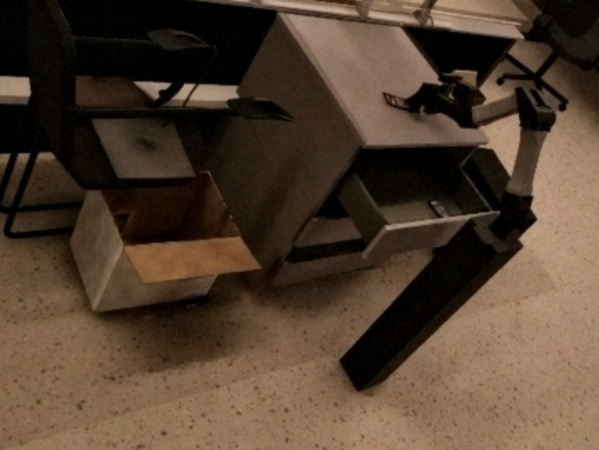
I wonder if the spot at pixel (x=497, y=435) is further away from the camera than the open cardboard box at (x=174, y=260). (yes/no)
yes
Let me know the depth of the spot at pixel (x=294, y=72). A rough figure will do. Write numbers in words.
eight feet
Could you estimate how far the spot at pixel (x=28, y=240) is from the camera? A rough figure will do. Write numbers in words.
eight feet
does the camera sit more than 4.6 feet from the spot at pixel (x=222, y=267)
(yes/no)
yes
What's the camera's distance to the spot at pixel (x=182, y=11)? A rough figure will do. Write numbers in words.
seven feet
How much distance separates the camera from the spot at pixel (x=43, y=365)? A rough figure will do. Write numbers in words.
seven feet
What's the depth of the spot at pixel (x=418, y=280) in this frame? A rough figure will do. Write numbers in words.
eight feet
